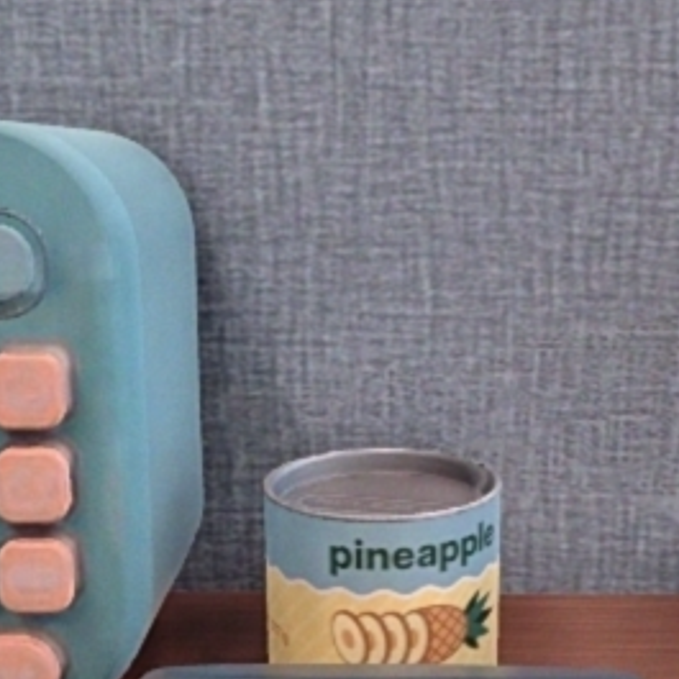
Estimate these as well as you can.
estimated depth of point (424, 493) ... 31 centimetres
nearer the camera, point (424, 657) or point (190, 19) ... Point (424, 657)
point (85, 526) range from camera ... 26 centimetres
